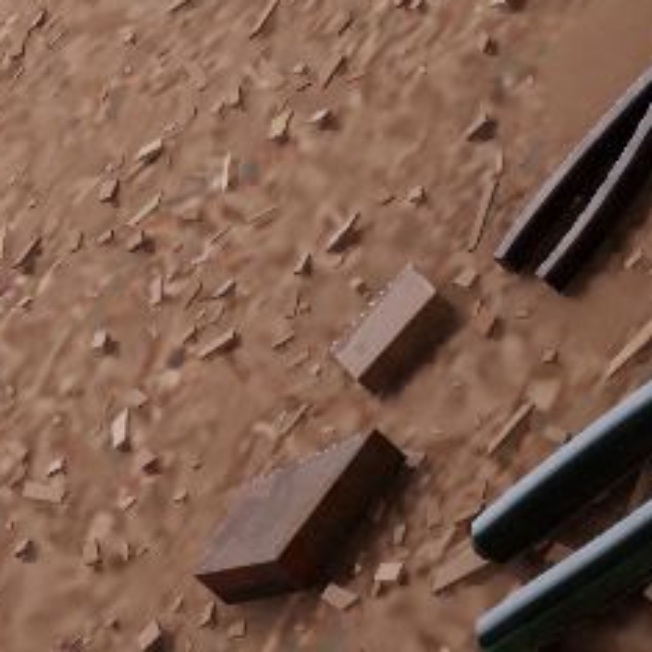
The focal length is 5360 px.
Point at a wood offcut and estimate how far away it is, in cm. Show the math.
Location: (403, 312)
Edges: (351, 374), (432, 284)
Size in pixels = √((432 − 351)² + (374 − 284)²) = 121 px
Real size ≈ 3.3 cm
Depth = focal length × real size ÷ size in pixels = 5360 × 3.3 ÷ 121 = 146.2 cm
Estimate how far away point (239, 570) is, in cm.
143.1
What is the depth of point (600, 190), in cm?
144.0
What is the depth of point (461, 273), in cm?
147.5
